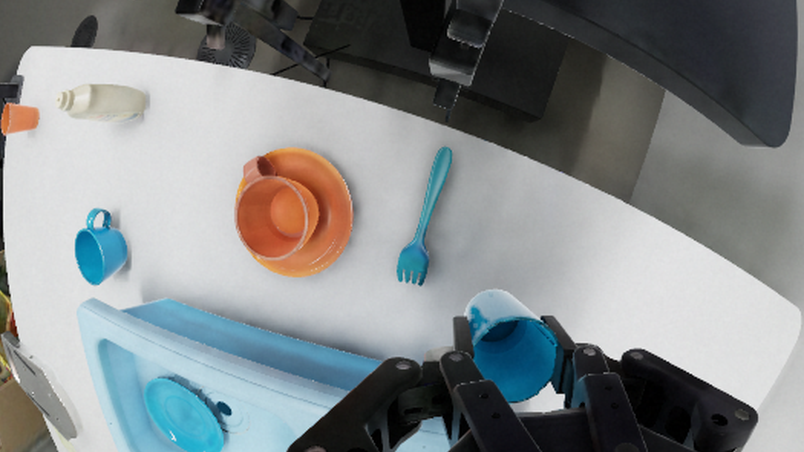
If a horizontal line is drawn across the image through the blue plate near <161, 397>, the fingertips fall above it.
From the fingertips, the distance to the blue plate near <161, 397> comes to 34.1 cm.
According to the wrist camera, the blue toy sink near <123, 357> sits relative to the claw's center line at 7.1 cm down.
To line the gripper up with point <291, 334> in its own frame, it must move 6.1 cm down.
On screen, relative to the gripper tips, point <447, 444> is lower.
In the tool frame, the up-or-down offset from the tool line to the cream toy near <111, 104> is 15.3 cm up.
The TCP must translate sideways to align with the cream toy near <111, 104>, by 30.7 cm left.
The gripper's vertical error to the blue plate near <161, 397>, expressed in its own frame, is 12.9 cm down.
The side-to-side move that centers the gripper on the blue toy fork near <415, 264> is 4.8 cm left.
